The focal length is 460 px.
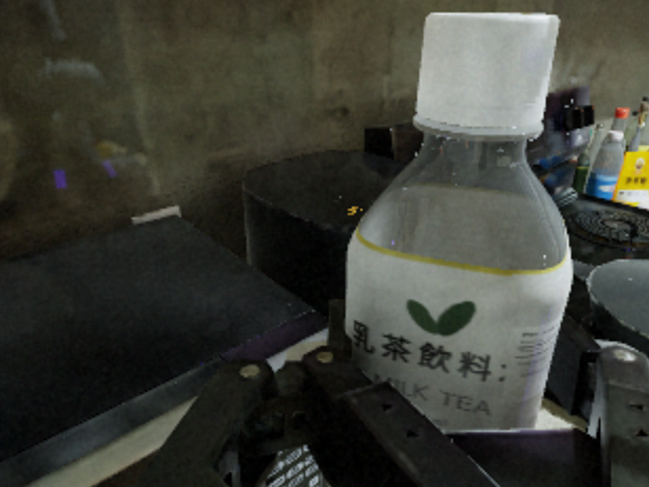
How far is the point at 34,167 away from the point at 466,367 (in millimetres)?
575

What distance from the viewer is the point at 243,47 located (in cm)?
65.6

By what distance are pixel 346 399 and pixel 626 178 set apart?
1391 mm

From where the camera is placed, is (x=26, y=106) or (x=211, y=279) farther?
(x=26, y=106)

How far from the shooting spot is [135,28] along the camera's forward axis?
1.852 ft

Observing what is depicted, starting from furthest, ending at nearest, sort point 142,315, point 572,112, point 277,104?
point 572,112
point 277,104
point 142,315

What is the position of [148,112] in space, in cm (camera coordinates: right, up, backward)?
(-22.1, 16.5, -60.4)

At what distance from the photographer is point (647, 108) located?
1218 mm

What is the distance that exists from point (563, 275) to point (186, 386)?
274mm

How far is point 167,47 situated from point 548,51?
0.586m

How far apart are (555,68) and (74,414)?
137.4 centimetres

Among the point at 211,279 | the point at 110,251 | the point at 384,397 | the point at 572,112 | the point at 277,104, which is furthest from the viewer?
the point at 572,112

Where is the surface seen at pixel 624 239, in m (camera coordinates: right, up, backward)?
(0.667, 0.009, -0.979)

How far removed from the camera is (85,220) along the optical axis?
1.961 ft

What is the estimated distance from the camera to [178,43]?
1.967ft

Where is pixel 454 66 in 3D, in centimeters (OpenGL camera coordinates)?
(2.9, 3.9, -10.1)

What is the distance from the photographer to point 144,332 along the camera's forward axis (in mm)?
374

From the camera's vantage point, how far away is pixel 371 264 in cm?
11.6

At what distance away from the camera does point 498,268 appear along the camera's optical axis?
10.4 centimetres

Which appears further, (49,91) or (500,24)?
(49,91)

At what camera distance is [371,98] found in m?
0.843

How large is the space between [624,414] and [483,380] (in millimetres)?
35

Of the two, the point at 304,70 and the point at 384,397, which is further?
the point at 304,70
